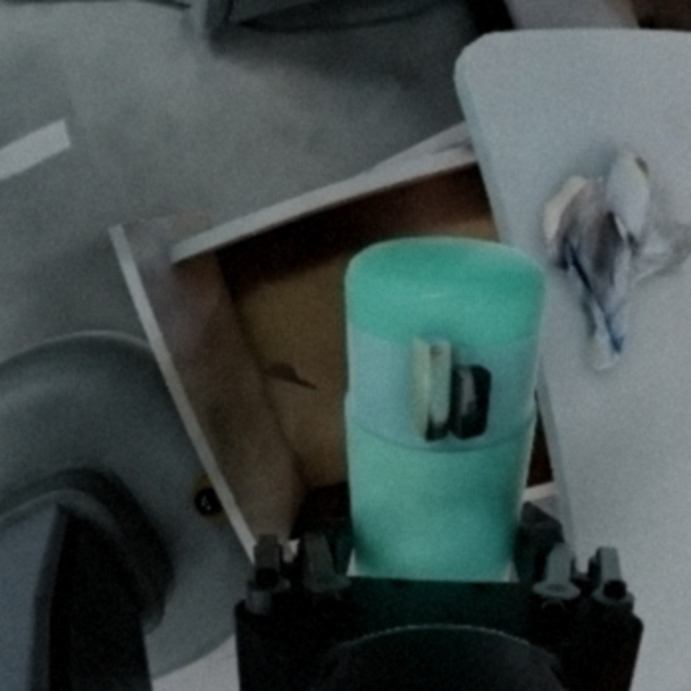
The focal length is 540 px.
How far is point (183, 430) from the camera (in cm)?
67.2
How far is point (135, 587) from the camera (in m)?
0.61
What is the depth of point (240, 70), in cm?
79.8
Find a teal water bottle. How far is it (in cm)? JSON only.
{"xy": [464, 442], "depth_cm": 15.5}
